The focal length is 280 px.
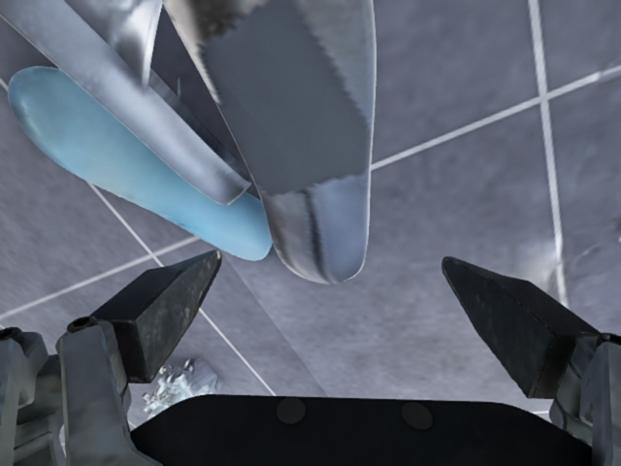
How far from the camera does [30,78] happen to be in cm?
24.2

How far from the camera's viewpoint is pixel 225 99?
16.2cm

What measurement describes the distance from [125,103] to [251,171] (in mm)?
81

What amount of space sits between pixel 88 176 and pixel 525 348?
36.1cm

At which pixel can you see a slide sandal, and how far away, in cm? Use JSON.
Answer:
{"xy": [286, 103], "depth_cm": 15.7}

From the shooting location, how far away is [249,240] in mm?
296

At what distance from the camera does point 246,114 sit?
0.544ft

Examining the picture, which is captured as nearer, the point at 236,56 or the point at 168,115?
the point at 236,56

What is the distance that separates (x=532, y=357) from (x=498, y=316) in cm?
1.5

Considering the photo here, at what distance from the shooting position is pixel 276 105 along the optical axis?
15.9 cm

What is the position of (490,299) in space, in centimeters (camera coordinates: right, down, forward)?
(5.7, 2.1, 9.0)

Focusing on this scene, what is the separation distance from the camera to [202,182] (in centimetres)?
19.5

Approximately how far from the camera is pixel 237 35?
13.6cm

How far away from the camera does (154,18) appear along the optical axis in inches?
6.00

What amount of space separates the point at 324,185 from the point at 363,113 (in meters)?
0.057

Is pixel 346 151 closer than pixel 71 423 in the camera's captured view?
No

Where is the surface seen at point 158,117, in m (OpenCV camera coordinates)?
(-0.092, -0.069, 0.171)

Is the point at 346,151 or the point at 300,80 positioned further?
the point at 346,151
